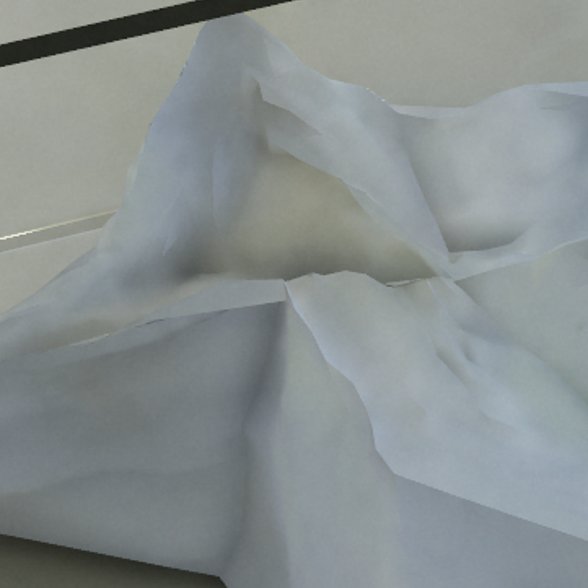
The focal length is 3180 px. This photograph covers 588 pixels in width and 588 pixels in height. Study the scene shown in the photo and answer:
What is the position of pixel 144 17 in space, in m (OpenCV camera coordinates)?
(-0.005, -0.009, 0.107)

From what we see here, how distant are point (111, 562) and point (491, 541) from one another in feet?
0.281

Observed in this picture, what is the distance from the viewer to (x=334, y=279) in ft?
1.176

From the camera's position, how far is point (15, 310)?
0.379 meters

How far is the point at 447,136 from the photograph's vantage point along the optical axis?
0.397 metres

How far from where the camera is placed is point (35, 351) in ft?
1.199

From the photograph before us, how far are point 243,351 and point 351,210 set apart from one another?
21mm

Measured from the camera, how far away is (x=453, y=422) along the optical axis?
1.107 feet

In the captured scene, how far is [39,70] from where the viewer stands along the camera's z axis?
0.473 meters

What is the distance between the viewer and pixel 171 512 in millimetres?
388

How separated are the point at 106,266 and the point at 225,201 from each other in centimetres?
1.6

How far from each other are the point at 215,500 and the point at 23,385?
3.3 cm

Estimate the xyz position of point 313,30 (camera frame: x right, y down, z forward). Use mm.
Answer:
(3, -39, 473)

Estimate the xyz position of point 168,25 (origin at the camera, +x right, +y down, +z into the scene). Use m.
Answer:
(-0.004, -0.009, 0.106)

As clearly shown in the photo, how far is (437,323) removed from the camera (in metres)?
0.353

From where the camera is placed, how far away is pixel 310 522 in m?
0.350
